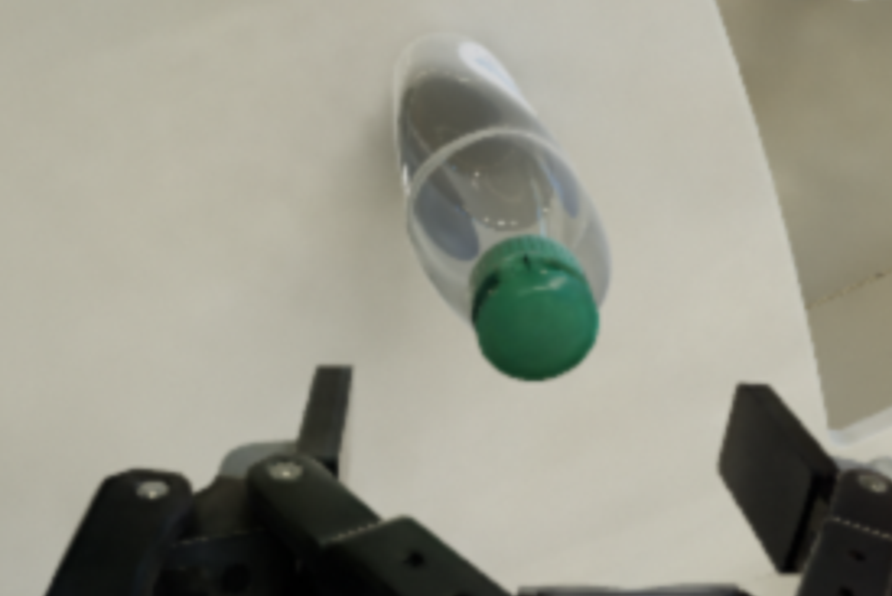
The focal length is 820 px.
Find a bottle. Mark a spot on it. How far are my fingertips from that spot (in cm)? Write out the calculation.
Where the fingertips would meet: at (538, 397), depth ≈ 17.0 cm
Bottle: at (457, 148), depth ≈ 20.8 cm
Forward = object depth − fingertip depth = 20.8 − 17.0 = 3.8 cm
Right of the fingertips ≈ -1.3 cm
Down from the fingertips ≈ -6.4 cm
Straight-line distance = √(forward² + right² + down²) = √(3.8² + (-1.3)² + (-6.4)²) = 7.6 cm
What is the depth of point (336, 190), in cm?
39.9
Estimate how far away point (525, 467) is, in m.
0.487
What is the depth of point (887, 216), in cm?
56.4
